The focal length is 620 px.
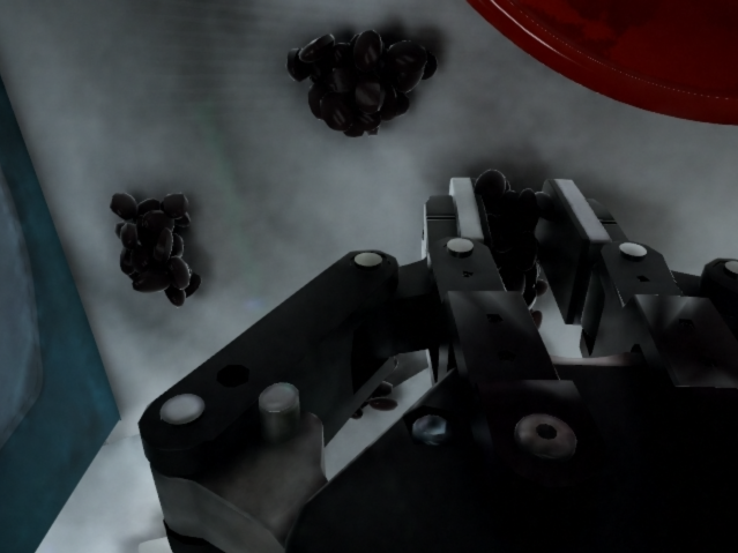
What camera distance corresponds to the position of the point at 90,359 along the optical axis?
196 millimetres

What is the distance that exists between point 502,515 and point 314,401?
4.1 centimetres

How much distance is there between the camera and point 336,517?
0.072 m

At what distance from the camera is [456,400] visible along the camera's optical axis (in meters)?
0.088

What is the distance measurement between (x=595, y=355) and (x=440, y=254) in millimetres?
36

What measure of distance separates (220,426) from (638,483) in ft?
0.176

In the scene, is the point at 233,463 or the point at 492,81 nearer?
the point at 233,463

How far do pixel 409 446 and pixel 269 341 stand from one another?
0.029m

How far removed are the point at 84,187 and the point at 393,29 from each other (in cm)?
9.8

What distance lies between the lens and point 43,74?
0.167 metres

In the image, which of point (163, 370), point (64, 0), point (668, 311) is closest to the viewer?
point (668, 311)

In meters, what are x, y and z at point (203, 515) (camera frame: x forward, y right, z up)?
(0.085, -0.022, -0.033)

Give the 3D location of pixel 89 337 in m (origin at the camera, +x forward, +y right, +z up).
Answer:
(0.196, -0.088, -0.019)

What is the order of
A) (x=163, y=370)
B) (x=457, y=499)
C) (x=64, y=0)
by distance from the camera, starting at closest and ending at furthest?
1. (x=457, y=499)
2. (x=64, y=0)
3. (x=163, y=370)

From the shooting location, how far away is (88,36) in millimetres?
163

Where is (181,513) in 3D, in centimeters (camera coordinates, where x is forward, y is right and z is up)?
(8.6, -2.6, -3.3)

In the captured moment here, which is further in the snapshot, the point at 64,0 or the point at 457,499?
the point at 64,0

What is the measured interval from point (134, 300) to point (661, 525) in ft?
0.541

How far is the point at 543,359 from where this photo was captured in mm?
86

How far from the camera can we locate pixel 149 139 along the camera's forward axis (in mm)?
173

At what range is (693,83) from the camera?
11.0 centimetres

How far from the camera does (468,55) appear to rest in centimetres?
16.1

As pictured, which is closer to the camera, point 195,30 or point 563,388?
point 563,388
